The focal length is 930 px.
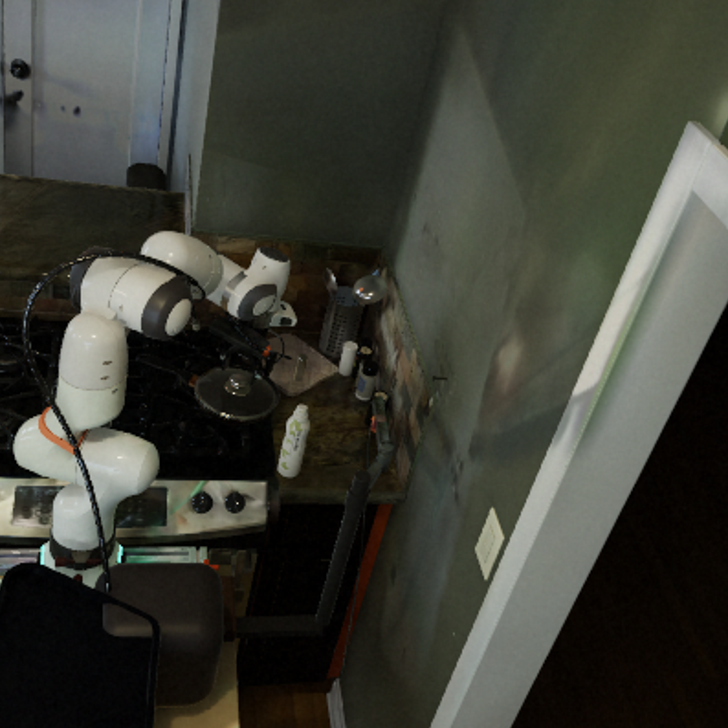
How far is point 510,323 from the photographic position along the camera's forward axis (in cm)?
169.4

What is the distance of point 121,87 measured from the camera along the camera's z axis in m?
3.690

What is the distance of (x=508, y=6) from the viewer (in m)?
1.784

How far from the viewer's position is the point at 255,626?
1.991 metres

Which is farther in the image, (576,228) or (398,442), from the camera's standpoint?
(398,442)

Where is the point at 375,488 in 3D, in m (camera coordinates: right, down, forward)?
(0.029, 0.297, 2.233)

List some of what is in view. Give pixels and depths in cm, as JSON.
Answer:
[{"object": "grate", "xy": [154, 395], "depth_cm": 226.0}, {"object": "glass lid", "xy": [246, 404], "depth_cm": 221.8}]

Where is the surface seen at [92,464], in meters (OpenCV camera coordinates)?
(-0.478, 0.178, 1.704)

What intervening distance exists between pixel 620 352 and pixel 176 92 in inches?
113.75

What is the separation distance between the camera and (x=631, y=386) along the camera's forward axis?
52.45 inches

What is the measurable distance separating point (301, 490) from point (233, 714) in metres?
0.530

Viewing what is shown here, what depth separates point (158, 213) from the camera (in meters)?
2.688

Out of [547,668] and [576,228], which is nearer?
[576,228]

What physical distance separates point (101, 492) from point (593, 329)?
0.930 metres

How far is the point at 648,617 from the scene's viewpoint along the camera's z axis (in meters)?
3.298

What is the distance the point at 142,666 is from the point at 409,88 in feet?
4.744

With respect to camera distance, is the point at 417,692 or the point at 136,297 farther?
the point at 417,692

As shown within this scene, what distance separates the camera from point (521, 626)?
167.0cm
